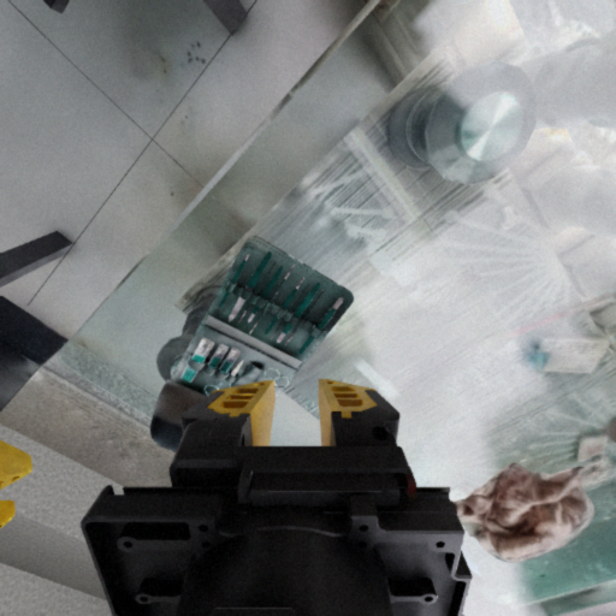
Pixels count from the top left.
Which is closer to the camera if you compare the point at (188, 436) and the point at (323, 306)?
Answer: the point at (188, 436)
Need depth of the point at (347, 557) from the camera. Report lengths in cm.
Answer: 7.8 cm
Any idea how far the point at (244, 331) is from the point at (544, 510)? Report lengths in cm.
Answer: 53.3 cm
Let me check the distance from the point at (276, 543) to the point at (188, 436). Report lengths in cm.
Answer: 4.3 cm
